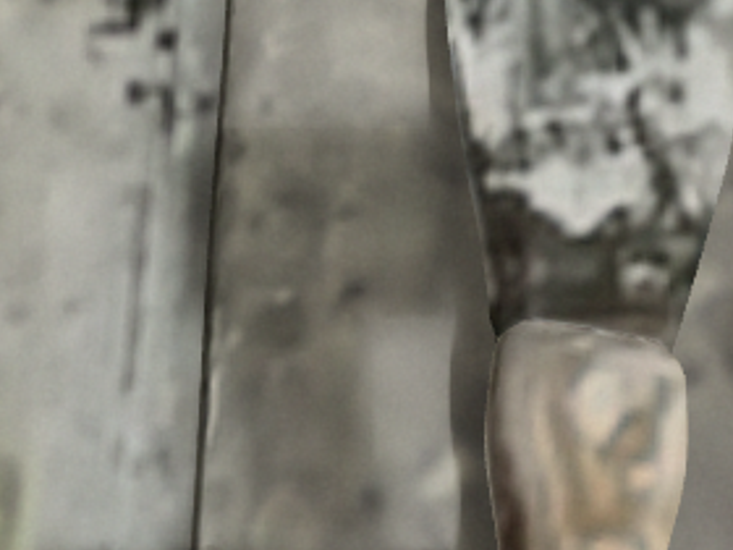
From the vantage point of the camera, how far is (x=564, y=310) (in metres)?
0.109

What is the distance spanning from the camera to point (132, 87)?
18.6cm

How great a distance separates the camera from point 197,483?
5.95 inches

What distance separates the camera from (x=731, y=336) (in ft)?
0.449

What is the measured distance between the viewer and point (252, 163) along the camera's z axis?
159mm

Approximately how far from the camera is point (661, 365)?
98mm

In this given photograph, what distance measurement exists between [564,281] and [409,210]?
0.153ft

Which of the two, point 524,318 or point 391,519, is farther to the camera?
point 391,519

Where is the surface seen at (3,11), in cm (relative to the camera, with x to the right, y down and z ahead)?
(-7.1, -5.3, 19.7)

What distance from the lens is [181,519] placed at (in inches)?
6.45

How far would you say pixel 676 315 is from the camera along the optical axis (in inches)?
4.09

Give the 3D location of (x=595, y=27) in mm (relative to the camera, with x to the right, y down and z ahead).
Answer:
(32, -35, 119)

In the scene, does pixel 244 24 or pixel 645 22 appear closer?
pixel 645 22

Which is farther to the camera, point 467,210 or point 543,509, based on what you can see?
point 467,210

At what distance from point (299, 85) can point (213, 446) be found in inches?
2.55

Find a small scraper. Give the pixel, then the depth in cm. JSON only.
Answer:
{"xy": [545, 35], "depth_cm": 12.1}

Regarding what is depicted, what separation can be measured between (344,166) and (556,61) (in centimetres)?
4.7
